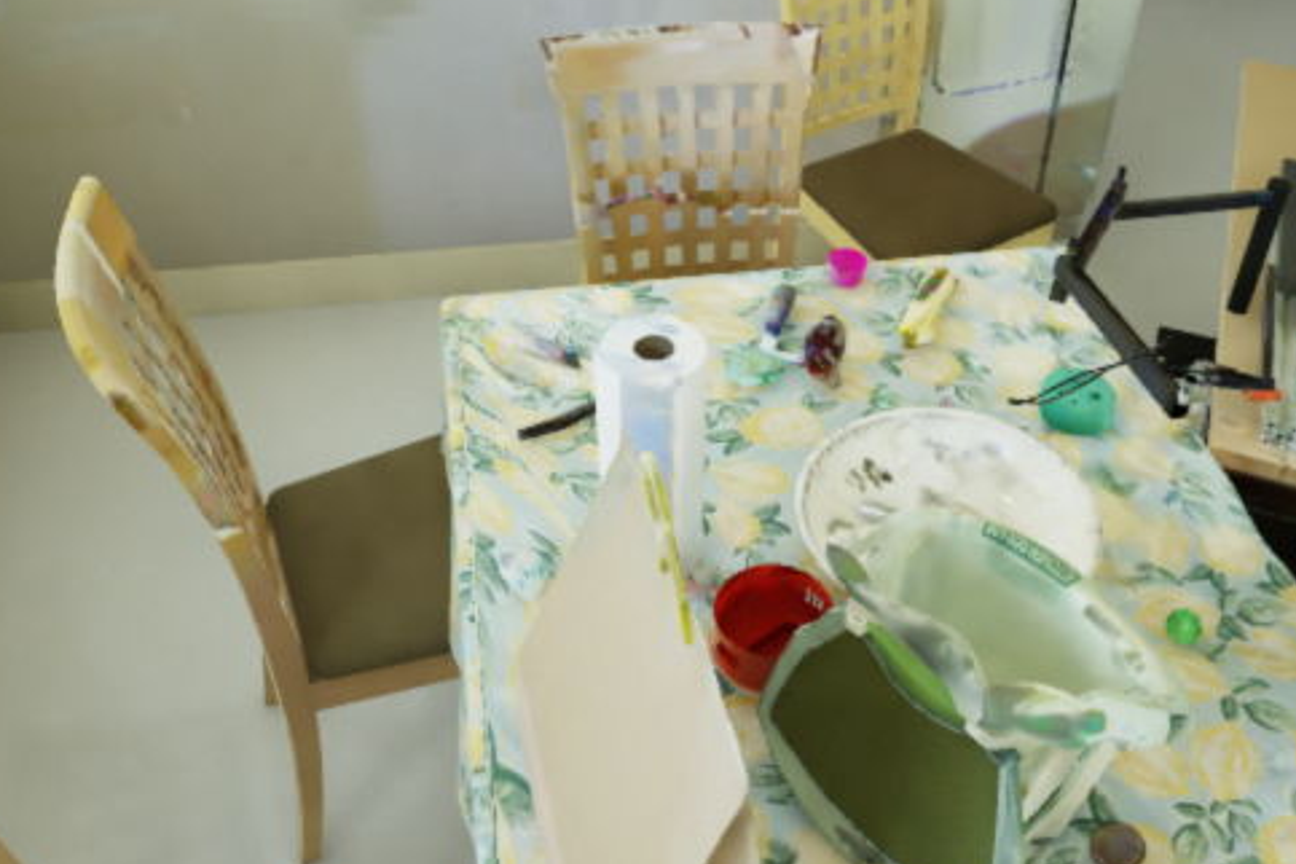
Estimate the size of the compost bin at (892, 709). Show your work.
Real size ~ 32.6 cm
Edges: (819, 831), (1067, 563)
Size in the image = sqrt((1067 - 819)**2 + (831 - 563)**2) = 365 px
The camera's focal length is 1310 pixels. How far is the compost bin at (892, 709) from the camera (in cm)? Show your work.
Depth = focal length * real size / size in the image = 1310 * 32.6 / 365 = 117.0 cm
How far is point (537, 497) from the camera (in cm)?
147.2
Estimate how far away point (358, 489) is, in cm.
187.0
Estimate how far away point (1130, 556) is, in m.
1.48
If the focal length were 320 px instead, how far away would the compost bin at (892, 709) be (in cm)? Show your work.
Depth = focal length * real size / size in the image = 320 * 32.6 / 365 = 28.6 cm
